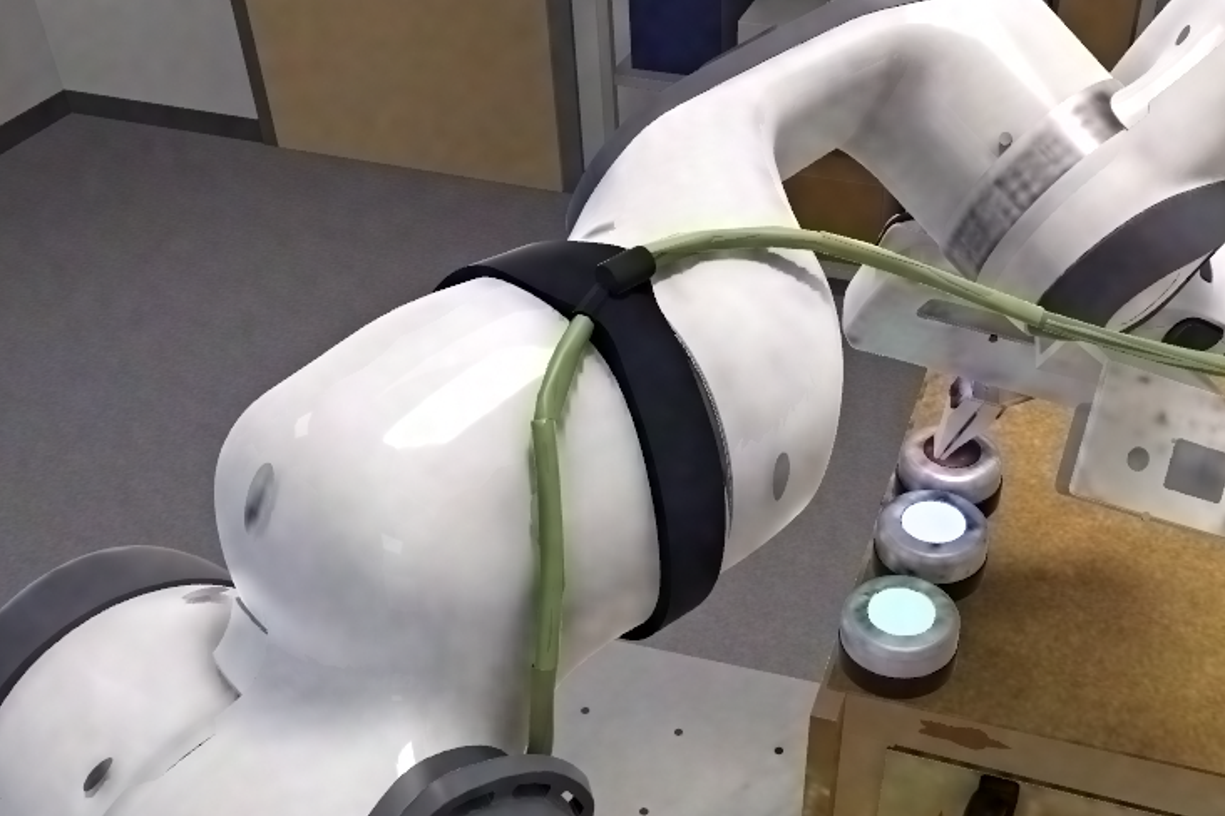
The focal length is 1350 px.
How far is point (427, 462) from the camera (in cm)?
32.0
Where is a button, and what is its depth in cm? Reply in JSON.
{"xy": [904, 642], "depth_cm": 75.6}
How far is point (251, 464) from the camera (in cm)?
32.8
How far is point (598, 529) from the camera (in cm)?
34.0
